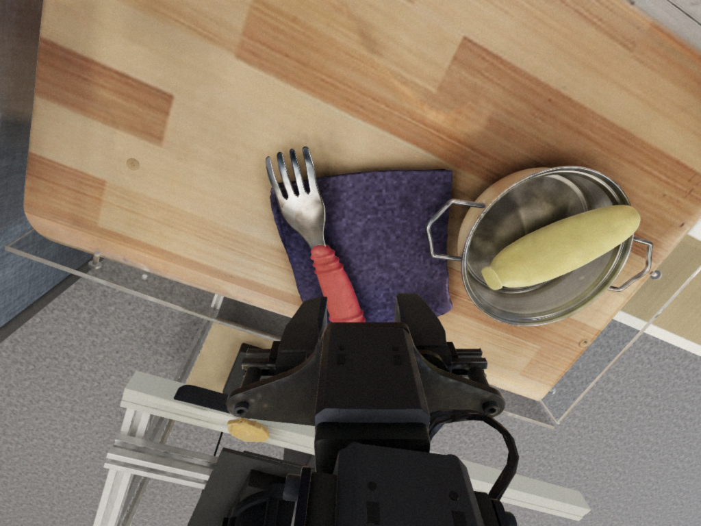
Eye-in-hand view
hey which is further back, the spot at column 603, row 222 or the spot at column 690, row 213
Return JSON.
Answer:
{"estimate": "spot at column 690, row 213"}
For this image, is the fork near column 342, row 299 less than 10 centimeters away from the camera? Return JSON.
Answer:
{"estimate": false}
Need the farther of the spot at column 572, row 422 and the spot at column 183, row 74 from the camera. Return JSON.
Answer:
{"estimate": "spot at column 572, row 422"}
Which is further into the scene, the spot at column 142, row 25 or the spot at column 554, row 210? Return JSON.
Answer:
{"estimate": "spot at column 554, row 210"}
